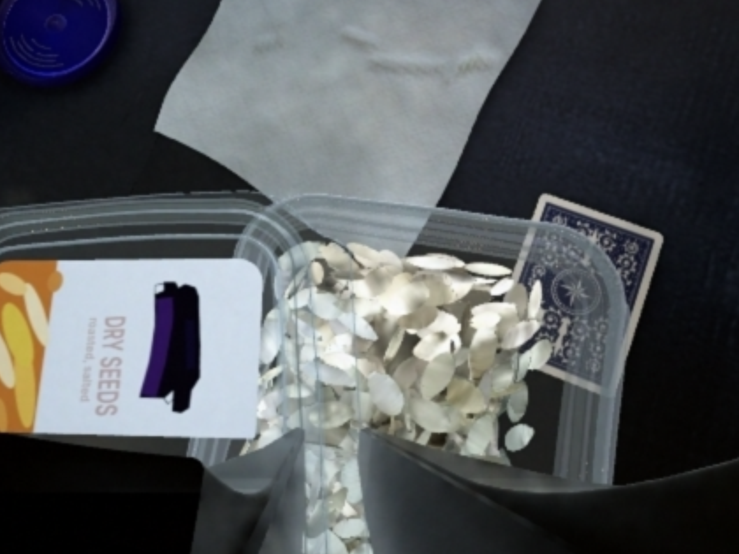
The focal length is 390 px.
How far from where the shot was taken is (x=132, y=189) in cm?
20.6

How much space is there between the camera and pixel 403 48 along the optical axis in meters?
0.235

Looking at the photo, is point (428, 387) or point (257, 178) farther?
point (257, 178)

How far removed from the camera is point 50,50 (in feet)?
0.700

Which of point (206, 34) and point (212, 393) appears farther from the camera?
point (206, 34)

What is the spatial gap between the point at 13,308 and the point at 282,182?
0.139 meters

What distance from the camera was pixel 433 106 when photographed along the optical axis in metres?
0.229

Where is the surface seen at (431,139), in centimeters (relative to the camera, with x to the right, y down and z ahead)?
(3.1, -7.5, 22.5)

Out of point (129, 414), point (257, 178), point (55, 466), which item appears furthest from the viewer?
point (257, 178)

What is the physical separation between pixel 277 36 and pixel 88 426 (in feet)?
0.738

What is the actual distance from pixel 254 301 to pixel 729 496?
0.341 feet

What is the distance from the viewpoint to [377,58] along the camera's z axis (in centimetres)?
23.0

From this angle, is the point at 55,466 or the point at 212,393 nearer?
the point at 55,466

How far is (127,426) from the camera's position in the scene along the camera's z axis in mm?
97

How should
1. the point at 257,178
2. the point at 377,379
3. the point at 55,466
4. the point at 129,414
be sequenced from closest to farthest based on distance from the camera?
the point at 55,466
the point at 129,414
the point at 377,379
the point at 257,178

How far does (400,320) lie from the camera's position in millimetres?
156

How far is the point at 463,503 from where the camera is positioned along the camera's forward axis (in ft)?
0.132

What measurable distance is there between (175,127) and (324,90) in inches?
3.47

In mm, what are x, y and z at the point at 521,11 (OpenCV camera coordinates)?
(81, -147, 241)

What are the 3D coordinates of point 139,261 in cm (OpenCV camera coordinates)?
(-7.1, -0.5, 11.1)

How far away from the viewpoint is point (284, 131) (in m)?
0.218
